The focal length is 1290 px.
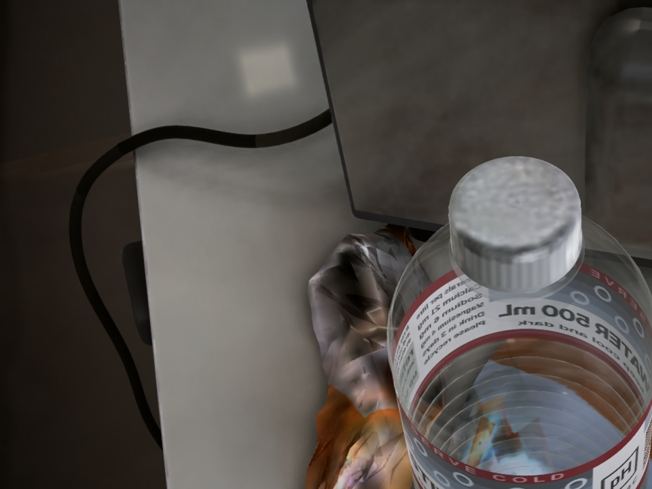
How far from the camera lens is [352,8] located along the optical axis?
410mm

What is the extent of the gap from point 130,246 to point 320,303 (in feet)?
0.343

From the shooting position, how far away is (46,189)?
1.596 m

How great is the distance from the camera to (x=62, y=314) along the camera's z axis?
57.93 inches

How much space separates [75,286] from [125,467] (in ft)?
0.836

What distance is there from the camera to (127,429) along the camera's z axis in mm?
1363

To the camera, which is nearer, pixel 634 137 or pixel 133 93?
pixel 634 137

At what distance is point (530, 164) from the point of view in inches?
10.77

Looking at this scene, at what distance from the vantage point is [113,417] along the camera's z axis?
1.375 metres

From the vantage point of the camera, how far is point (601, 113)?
0.370 m

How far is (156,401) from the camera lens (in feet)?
4.523

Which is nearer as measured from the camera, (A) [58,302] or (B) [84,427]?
(B) [84,427]

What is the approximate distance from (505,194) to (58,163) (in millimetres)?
1404

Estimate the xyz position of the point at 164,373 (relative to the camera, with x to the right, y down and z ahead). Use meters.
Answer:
(-0.062, 0.049, 0.492)

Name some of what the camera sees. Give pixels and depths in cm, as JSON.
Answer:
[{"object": "power cord", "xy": [164, 132], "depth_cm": 55.0}]

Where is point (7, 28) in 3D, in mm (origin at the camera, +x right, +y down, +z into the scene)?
(-445, -302, 1796)

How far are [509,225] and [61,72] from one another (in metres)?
1.527

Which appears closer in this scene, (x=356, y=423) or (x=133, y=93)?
(x=356, y=423)
